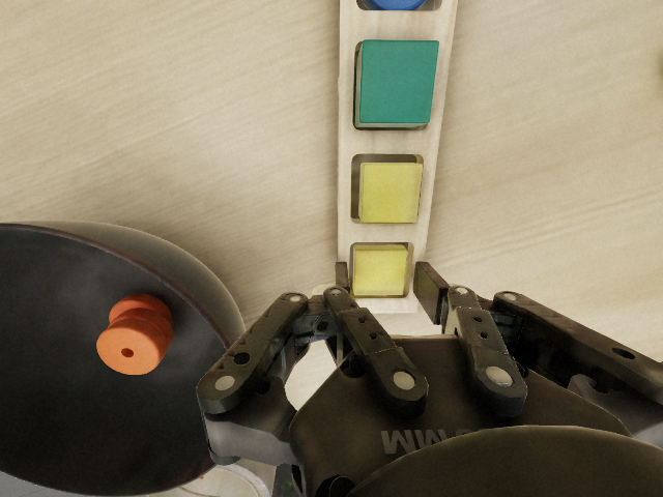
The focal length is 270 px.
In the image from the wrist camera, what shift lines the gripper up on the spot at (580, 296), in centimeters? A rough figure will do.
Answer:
right by 15; down by 2
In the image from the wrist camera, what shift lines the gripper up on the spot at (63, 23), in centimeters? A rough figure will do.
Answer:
left by 17; up by 14
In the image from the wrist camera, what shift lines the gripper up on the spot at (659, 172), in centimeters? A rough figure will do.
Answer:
right by 17; up by 6
